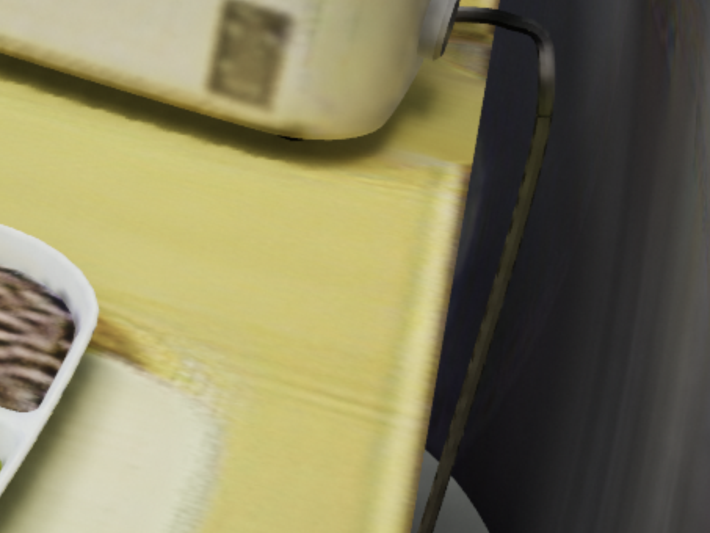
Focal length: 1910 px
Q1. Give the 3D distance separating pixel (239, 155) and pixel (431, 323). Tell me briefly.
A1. The distance is about 97 mm.

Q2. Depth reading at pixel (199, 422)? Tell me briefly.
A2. Roughly 462 mm from the viewpoint.

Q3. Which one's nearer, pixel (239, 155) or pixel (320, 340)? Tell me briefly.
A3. It's pixel (320, 340).

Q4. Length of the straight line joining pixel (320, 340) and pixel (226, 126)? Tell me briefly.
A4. About 121 mm.

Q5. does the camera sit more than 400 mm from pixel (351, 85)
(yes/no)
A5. Yes

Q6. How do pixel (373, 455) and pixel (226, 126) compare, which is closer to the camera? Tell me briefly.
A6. Pixel (373, 455) is closer.

